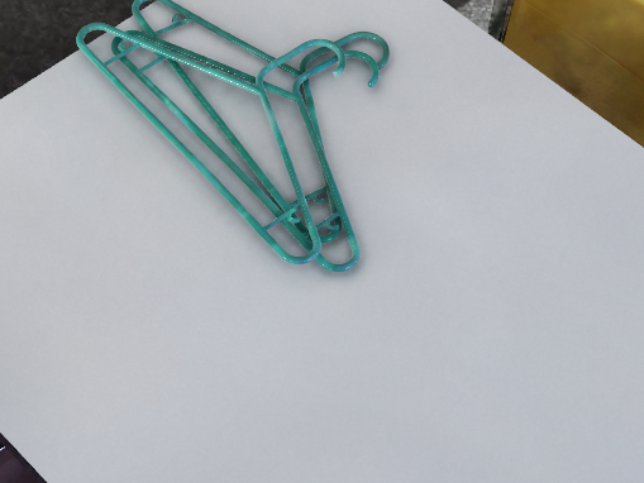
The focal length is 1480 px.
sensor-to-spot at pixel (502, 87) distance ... 5.6 ft
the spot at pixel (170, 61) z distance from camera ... 5.6 ft
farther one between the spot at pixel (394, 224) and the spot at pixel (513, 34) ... The spot at pixel (513, 34)
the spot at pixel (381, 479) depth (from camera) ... 4.7 ft
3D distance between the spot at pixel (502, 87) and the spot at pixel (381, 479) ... 1.7 ft
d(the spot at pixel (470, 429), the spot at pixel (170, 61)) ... 1.9 ft
